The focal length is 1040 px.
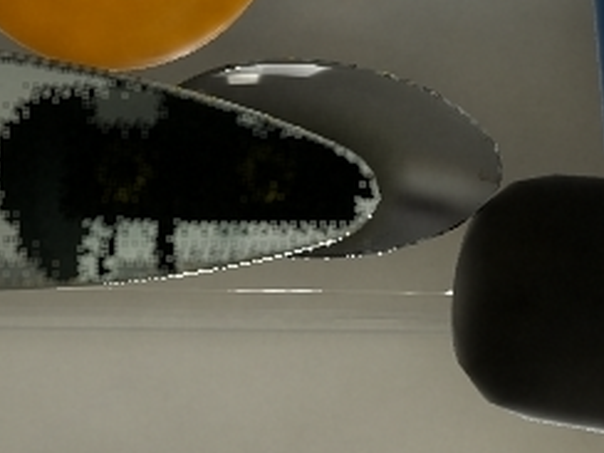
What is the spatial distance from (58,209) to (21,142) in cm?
1.5

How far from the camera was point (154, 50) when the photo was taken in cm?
18.4

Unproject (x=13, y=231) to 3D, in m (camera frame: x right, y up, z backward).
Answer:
(-0.055, -0.001, -0.194)

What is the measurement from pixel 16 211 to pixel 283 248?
51mm

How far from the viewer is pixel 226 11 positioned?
18.4 centimetres

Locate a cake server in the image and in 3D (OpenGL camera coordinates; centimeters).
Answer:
(102, 149), at (-3.7, 1.4, -19.1)

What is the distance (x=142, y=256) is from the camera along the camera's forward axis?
0.651 ft

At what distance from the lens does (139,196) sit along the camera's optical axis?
0.194 m

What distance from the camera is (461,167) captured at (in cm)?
20.4

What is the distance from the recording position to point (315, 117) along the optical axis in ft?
0.675

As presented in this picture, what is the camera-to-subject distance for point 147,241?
19.8cm

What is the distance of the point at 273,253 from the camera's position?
201 millimetres

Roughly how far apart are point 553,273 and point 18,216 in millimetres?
98

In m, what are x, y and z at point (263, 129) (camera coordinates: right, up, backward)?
(-0.007, 0.018, -0.192)
